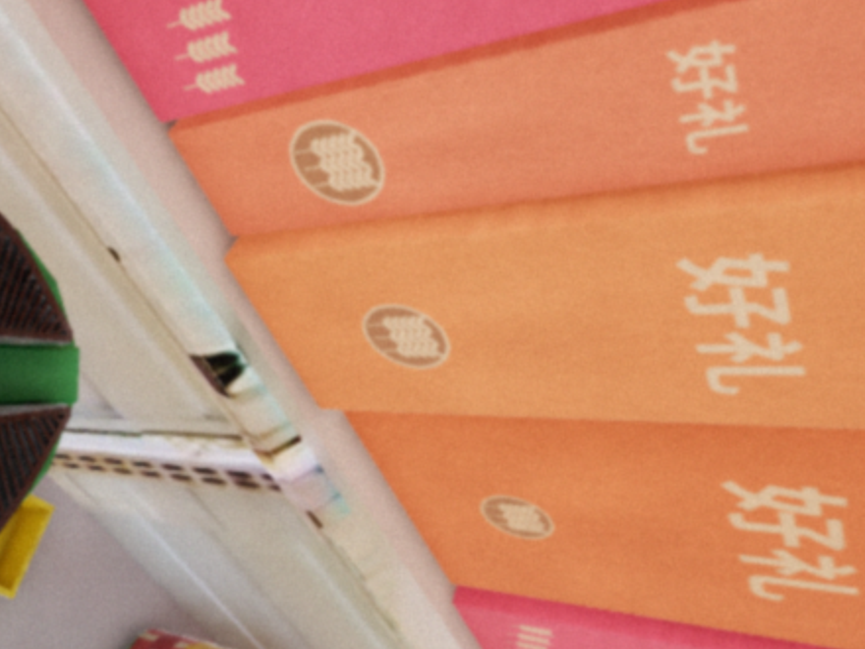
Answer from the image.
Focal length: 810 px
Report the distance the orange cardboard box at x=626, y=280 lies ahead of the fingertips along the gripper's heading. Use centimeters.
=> about 16.3 cm
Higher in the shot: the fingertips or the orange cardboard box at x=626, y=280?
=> the orange cardboard box at x=626, y=280
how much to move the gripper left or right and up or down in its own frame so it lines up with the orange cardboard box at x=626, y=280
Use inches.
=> 7.4 in to the right / 1.5 in up
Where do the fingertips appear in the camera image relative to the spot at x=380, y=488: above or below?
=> above
